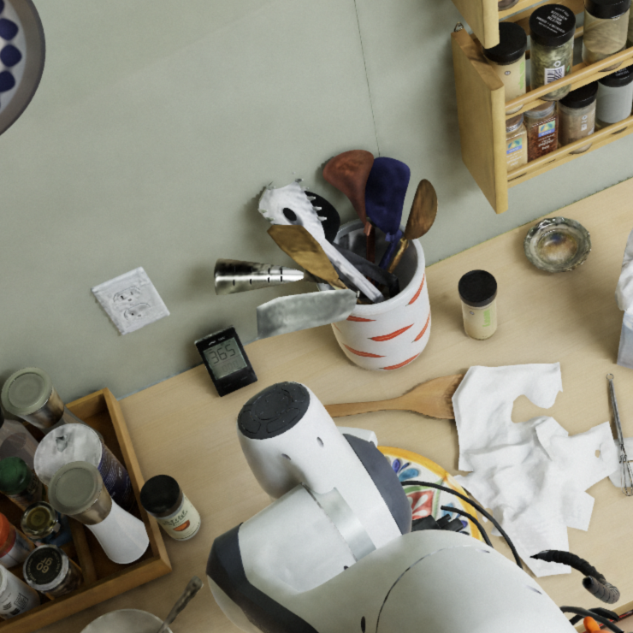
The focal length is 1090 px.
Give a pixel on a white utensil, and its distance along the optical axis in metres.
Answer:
(298, 207), 1.312 metres

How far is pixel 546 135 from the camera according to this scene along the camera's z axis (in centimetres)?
130.5

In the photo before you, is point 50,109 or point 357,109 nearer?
point 50,109

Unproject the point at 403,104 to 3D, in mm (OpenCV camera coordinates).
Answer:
(101, -246, 1264)

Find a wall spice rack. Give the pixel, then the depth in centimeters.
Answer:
[491,138], 122.3 centimeters

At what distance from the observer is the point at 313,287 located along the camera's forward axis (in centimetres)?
149.8

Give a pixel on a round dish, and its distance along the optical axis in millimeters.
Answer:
[549, 247], 1529 millimeters

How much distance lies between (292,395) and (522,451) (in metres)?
0.524

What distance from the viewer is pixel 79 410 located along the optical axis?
1.489m

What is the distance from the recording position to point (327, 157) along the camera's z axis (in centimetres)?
128.8

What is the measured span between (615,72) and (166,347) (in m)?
0.677

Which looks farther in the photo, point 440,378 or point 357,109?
point 440,378

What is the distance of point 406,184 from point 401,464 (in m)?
0.355

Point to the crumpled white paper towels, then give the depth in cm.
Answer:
(518,478), 135.8 cm

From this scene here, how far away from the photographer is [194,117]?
1.154 meters

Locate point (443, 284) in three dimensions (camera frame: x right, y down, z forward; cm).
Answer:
(17.9, -4.5, 153.1)

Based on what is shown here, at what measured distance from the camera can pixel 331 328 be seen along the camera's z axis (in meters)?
1.527

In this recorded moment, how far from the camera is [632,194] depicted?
155.3cm

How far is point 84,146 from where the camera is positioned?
1.128m

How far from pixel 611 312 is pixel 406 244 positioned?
0.312m

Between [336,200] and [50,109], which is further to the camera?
[336,200]

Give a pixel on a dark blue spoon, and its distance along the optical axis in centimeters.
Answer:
(393, 186), 132.9 centimeters
